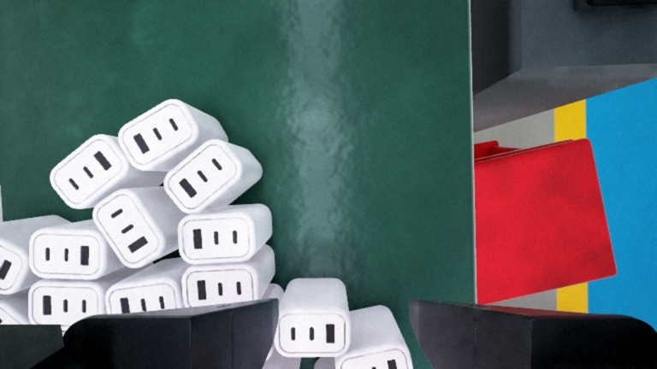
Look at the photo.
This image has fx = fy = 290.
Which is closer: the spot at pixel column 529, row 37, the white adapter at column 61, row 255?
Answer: The white adapter at column 61, row 255
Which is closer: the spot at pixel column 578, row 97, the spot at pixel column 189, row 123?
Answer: The spot at pixel column 189, row 123
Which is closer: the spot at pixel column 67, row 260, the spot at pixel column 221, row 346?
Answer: The spot at pixel column 221, row 346
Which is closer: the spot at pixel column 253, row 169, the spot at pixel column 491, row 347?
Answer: The spot at pixel column 491, row 347
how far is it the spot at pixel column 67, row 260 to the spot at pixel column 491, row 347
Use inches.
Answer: 8.4 inches
